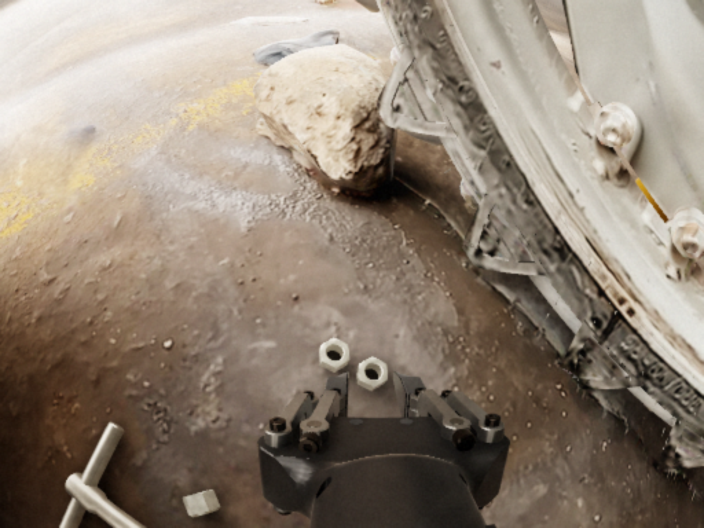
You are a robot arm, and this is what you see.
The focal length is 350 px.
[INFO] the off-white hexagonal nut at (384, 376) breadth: 0.021 m
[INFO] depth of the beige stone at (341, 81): 0.311 m
